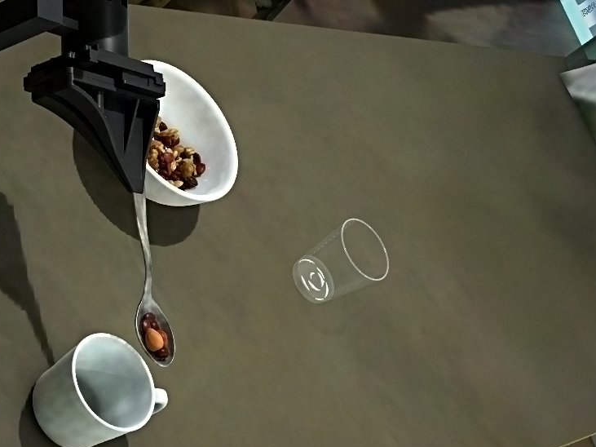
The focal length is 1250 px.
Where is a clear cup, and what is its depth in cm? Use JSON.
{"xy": [347, 258], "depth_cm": 136.4}
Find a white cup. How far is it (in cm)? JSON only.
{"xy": [91, 376], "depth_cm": 113.1}
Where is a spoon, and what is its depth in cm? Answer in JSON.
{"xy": [146, 303], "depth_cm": 107.3}
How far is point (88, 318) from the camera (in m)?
1.19
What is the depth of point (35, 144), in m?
1.24
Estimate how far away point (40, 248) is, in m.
1.18
